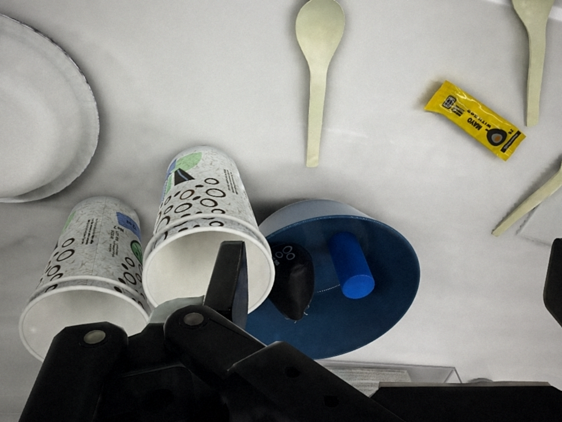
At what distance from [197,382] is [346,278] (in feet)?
1.244

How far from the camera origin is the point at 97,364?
0.329ft

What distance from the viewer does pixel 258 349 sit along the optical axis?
0.337 feet

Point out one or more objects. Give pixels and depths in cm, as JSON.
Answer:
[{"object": "plastic spoon", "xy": [321, 28], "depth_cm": 41.3}, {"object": "blue cylinder", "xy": [348, 248], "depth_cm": 50.9}, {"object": "paper cups", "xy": [86, 239], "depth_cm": 41.6}, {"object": "yellow packet", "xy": [450, 98], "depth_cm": 45.9}]

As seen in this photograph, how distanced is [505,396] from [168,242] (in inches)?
10.88

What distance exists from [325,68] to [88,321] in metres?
0.274

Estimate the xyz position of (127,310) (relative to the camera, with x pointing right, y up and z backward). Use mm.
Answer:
(-125, -80, -451)

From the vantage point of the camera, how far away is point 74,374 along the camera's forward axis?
0.097 m

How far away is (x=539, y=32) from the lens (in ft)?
1.414

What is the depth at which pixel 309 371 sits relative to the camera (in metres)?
0.090

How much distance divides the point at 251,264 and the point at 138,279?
3.33 inches

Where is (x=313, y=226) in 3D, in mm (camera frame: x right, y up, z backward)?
(31, -14, -520)

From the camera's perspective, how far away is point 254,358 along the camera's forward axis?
0.308 feet

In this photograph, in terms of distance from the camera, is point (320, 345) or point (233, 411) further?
point (320, 345)

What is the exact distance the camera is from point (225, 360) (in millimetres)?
100

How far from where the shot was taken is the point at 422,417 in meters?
0.091

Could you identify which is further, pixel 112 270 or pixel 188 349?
pixel 112 270
